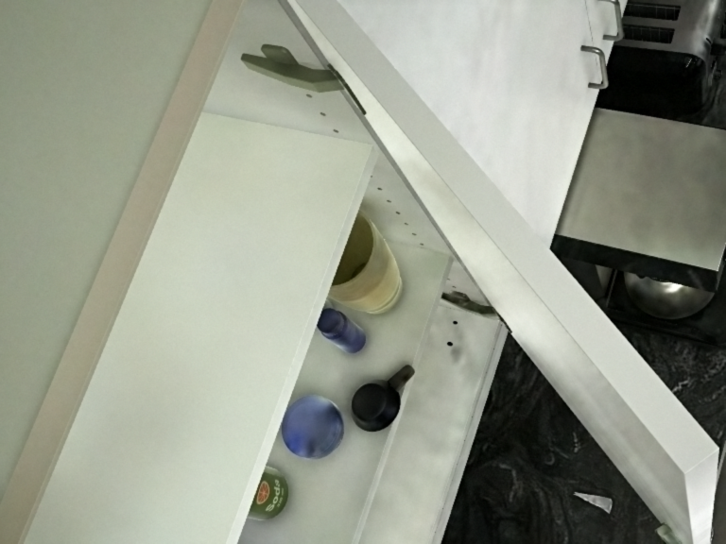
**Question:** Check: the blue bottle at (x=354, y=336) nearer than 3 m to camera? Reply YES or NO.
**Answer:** YES

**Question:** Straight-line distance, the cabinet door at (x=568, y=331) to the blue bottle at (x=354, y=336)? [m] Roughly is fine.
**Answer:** 0.63

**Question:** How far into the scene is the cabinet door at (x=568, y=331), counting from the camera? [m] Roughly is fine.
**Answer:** 0.45

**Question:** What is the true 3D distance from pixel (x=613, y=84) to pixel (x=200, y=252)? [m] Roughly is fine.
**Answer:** 1.24

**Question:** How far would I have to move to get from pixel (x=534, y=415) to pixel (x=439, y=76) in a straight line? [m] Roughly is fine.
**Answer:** 1.07

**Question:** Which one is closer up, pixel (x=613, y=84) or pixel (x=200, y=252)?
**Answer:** pixel (x=200, y=252)

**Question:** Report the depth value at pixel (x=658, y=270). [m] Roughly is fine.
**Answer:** 1.44

